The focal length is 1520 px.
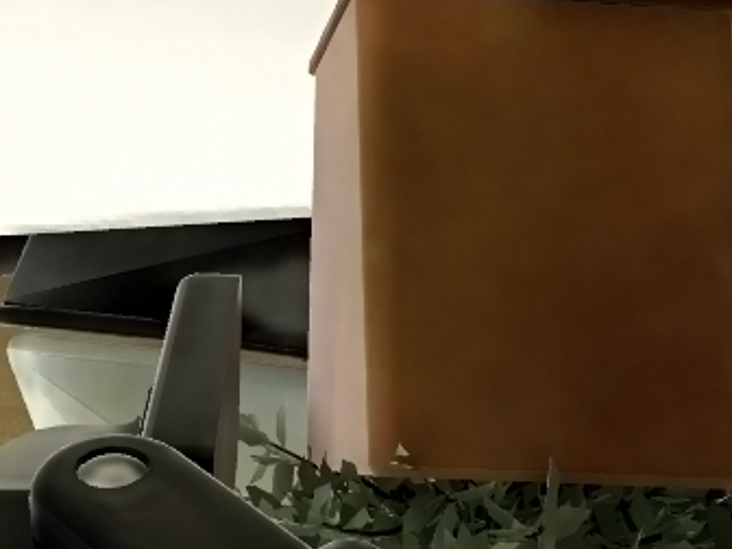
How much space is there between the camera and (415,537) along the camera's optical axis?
0.711ft

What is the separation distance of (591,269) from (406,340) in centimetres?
2.9

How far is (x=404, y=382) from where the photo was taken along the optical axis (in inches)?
8.08

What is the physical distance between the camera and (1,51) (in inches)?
20.26

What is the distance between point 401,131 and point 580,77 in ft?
0.10

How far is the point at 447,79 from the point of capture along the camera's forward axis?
21.9 centimetres

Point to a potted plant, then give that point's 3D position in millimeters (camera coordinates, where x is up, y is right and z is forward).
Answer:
[443, 347], at (-10, 10, 207)

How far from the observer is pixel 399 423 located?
0.668 ft

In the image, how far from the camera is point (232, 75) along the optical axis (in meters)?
0.54

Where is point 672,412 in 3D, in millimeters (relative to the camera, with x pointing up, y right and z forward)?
(-19, 42, 210)

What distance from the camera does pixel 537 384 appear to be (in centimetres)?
20.8

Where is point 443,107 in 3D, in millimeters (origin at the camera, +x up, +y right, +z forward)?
(24, 11, 217)

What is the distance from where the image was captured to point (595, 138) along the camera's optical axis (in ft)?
0.72
